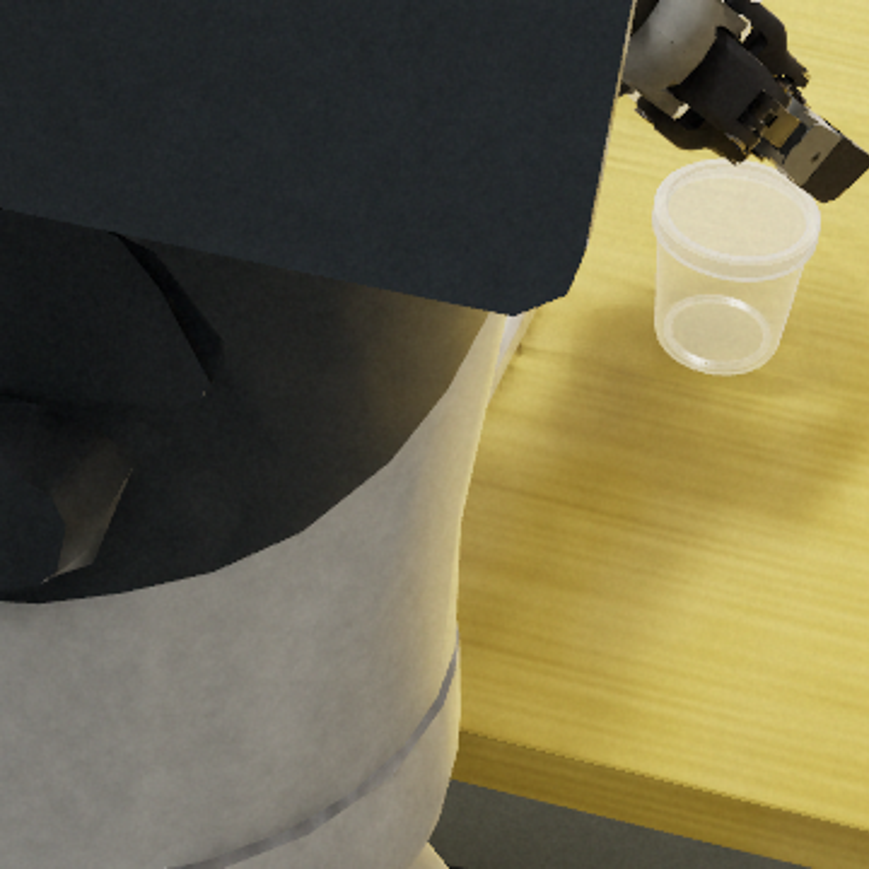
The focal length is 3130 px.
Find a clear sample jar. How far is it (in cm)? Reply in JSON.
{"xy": [732, 298], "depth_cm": 105.8}
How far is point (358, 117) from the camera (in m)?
0.43
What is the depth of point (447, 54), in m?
0.43
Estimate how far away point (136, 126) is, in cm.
43.5
